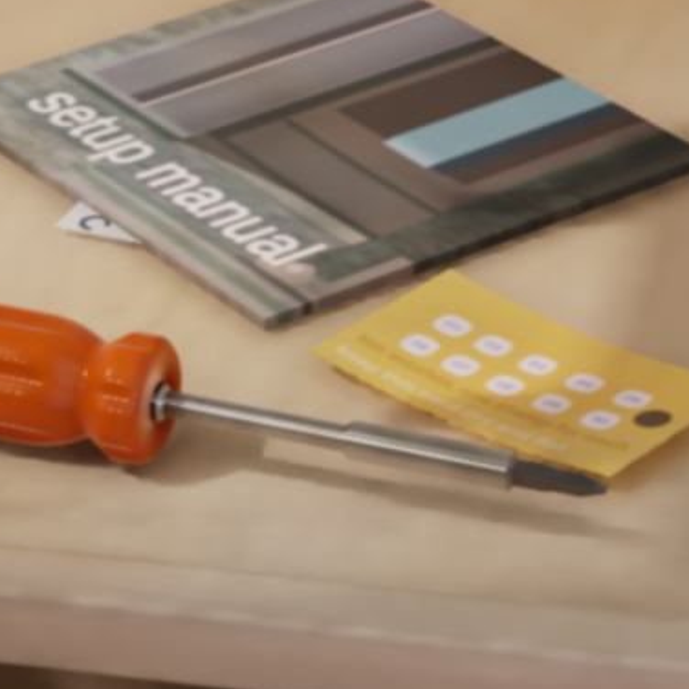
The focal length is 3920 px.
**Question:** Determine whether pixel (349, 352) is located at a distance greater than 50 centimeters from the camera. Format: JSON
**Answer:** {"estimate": true}

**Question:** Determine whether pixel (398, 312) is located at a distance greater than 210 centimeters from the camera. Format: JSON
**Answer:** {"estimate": false}

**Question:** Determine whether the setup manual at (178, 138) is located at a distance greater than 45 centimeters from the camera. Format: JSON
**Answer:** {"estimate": true}

